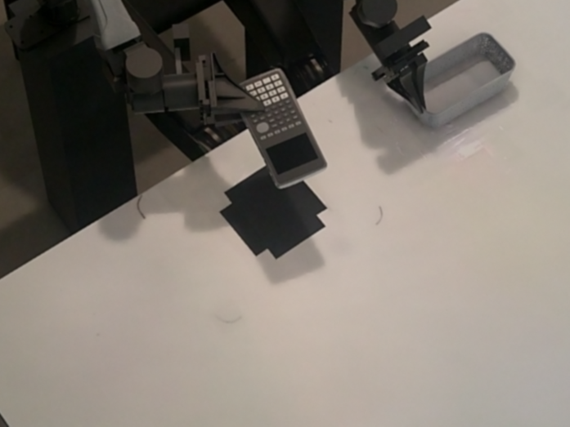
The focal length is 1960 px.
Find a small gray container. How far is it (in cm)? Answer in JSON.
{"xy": [475, 77], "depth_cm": 333.5}
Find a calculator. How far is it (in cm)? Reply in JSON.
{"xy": [280, 154], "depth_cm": 305.8}
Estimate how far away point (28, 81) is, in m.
3.665
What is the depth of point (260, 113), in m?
3.082
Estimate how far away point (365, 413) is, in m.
3.013
